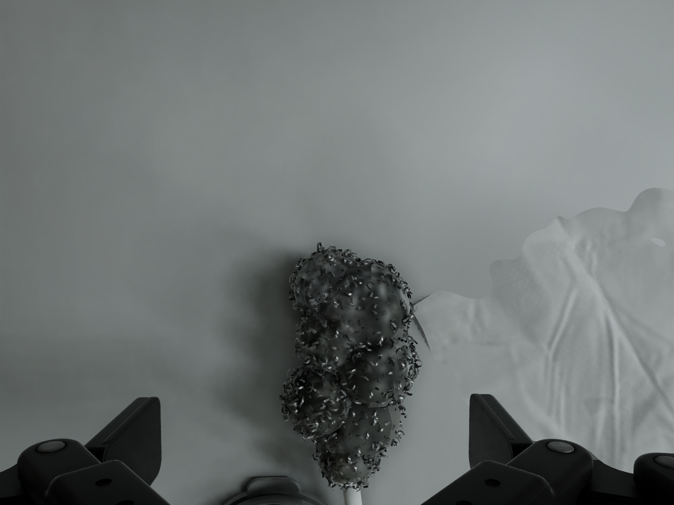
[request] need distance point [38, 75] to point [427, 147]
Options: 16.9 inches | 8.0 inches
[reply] 8.0 inches
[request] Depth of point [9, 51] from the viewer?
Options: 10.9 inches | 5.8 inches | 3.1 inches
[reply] 10.9 inches
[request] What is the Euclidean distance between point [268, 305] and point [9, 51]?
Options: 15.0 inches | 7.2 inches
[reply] 7.2 inches
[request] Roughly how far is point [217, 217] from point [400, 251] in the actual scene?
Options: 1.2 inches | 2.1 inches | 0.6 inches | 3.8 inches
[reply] 3.8 inches
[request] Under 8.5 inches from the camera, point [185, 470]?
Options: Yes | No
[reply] No
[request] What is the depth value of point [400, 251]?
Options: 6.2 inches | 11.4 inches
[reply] 11.4 inches
